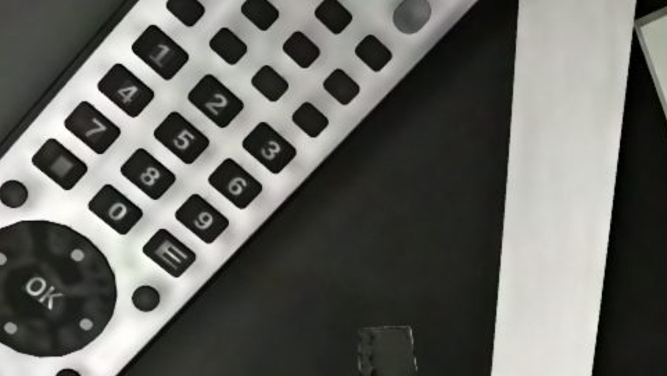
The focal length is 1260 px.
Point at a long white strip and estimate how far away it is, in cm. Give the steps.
Position in the image: (556, 110)
Edge pixels: (507, 168), (615, 181)
Size in the image = √((615 − 507)² + (181 − 168)²) = 109 px
Actual size ≈ 2.3 cm
Distance = focal length × actual size / size in the image = 1260 × 2.3 / 109 = 26.6 cm
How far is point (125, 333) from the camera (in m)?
0.259
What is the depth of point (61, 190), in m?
0.245
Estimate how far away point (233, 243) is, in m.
0.252
